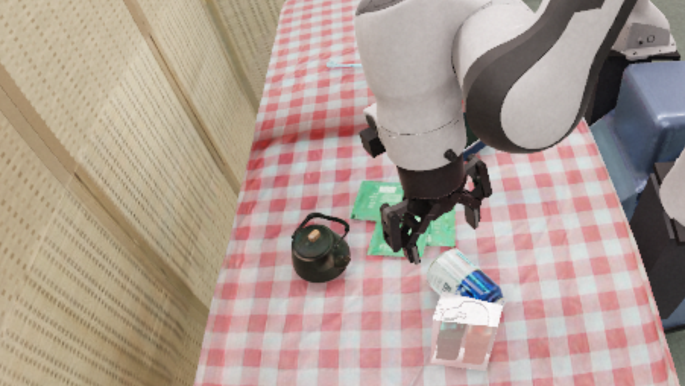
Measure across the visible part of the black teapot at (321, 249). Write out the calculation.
Actual size: about 11.5 cm
Edge pixels: (321, 212), (321, 282)
Size in the image = 282 - 212 = 70 px
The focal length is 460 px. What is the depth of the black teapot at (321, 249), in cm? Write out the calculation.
Depth = focal length * actual size / size in the image = 460 * 11.5 / 70 = 75.6 cm
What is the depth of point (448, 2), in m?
0.364
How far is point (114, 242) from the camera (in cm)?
94.0
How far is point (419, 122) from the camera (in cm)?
41.5
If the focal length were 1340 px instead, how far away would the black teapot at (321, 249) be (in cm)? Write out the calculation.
Depth = focal length * actual size / size in the image = 1340 * 11.5 / 70 = 220.1 cm
